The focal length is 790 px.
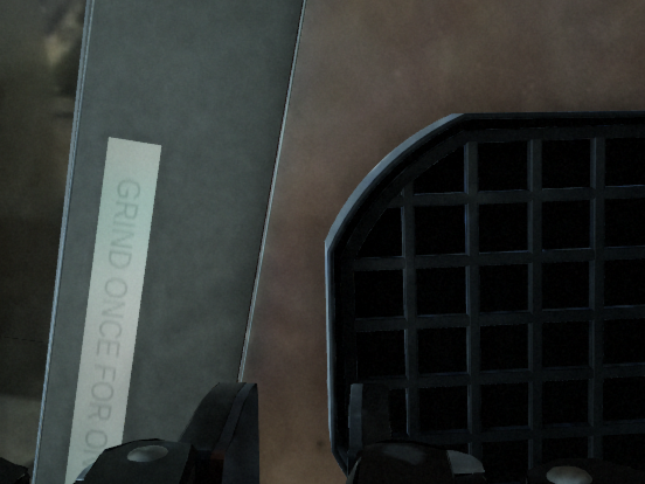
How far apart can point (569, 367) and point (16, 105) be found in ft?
3.31

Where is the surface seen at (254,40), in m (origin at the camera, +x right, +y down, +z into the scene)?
(-0.018, -0.054, 0.211)

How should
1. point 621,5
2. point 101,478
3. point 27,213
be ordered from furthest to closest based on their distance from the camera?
point 27,213 > point 621,5 > point 101,478

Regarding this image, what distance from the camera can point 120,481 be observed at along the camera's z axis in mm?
84

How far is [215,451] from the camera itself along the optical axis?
101 mm

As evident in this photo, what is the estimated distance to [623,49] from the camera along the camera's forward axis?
0.683 feet

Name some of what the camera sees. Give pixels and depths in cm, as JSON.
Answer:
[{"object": "drip tray grid", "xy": [473, 318], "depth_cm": 17.6}]

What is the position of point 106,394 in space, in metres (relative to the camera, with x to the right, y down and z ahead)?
(-0.060, 0.042, 0.223)

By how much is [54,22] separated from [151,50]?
91.4cm

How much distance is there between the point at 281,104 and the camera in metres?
0.21

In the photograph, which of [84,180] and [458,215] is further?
[84,180]

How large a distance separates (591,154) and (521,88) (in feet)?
0.14

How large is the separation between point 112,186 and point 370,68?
0.249ft

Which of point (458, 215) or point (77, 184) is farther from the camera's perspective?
point (77, 184)

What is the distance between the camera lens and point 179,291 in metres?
0.22

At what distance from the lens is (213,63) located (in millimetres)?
212

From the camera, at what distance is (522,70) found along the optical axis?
8.22 inches

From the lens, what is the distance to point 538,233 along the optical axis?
0.17 meters
